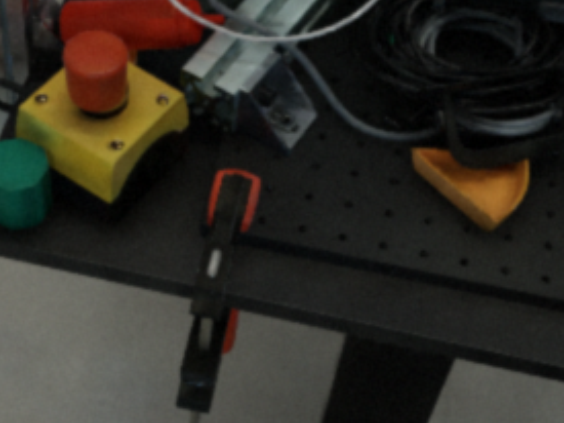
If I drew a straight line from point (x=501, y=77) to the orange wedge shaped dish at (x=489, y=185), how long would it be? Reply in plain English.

Just about 6.9 cm.

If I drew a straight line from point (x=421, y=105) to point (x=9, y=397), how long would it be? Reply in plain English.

Just about 83.1 cm.

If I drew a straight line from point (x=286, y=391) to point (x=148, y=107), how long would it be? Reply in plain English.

Just about 81.8 cm.

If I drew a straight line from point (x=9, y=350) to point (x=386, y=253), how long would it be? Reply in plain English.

Just about 86.0 cm.

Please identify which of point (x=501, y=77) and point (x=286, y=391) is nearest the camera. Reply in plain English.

Should be point (x=501, y=77).

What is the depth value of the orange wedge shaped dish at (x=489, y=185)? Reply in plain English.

Approximately 80.0 cm.

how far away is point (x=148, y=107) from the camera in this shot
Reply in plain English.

That's 75.9 cm.

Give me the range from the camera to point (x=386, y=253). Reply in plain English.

It's 76.8 cm away.

